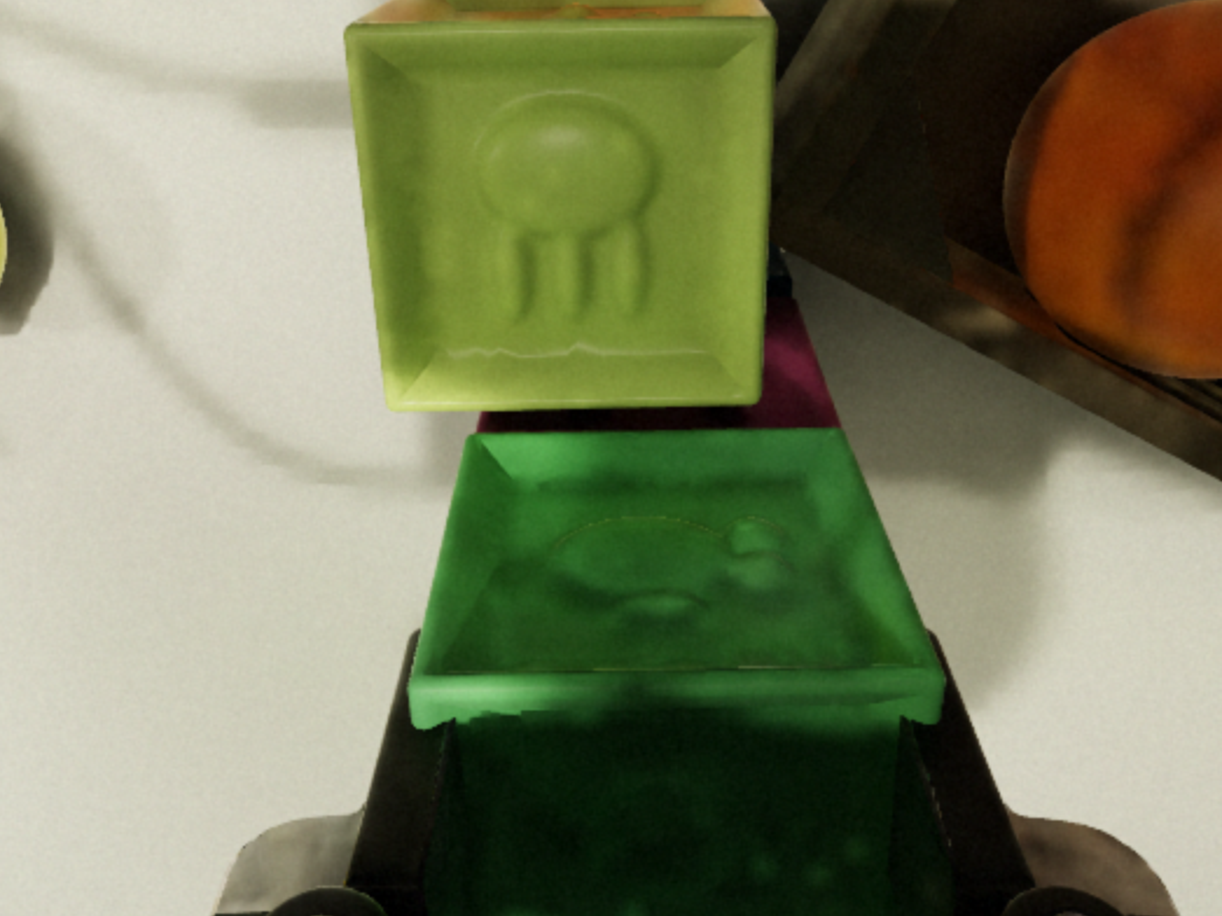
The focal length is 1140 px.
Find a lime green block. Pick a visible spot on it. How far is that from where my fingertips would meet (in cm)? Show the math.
Where the fingertips would meet: pixel (669, 673), depth ≈ 13.8 cm
Lime green block: pixel (533, 211), depth ≈ 15.2 cm
Forward = object depth - fingertip depth = 15.2 - 13.8 = 1.4 cm
Right of the fingertips ≈ -1.7 cm
Down from the fingertips ≈ -5.8 cm
Straight-line distance = sqrt(forward^2 + right^2 + down^2) = sqrt(1.4^2 + (-1.7)^2 + (-5.8)^2) = 6.2 cm
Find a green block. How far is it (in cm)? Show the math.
Position in the image: (606, 692)
Edges: (458, 738), (899, 730)
Size in pixels = sqrt((899 - 458)^2 + (738 - 730)^2) = 441 px
True size ≈ 4.6 cm
Distance from the camera = focal length * true size / size in pixels = 1140 * 4.6 / 441 = 11.9 cm
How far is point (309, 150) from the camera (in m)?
0.256
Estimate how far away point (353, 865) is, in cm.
10.0
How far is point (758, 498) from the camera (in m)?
0.152
